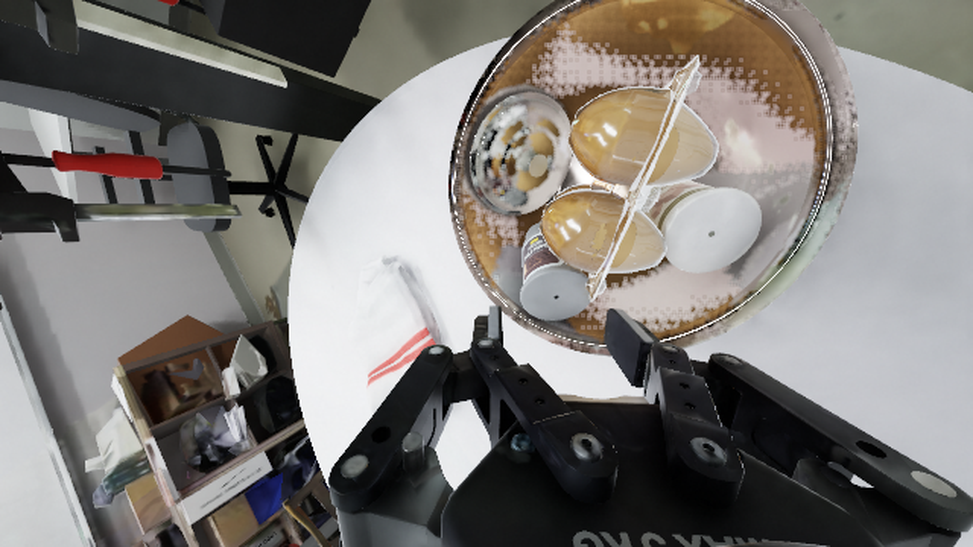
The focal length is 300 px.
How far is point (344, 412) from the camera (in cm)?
52.4
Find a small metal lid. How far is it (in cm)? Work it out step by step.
Pixel: (526, 134)
Edges: (521, 93), (521, 214)
Size in the image = 214 − 93 = 121 px
True size ≈ 8.3 cm
Distance = focal length × true size / size in the image = 300 × 8.3 / 121 = 20.6 cm
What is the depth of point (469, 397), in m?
0.113
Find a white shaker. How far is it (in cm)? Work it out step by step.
Pixel: (733, 221)
Edges: (693, 273), (708, 187)
Size in the image = √((708 − 693)² + (273 − 187)²) = 87 px
True size ≈ 4.5 cm
Distance = focal length × true size / size in the image = 300 × 4.5 / 87 = 15.5 cm
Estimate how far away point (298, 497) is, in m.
1.148
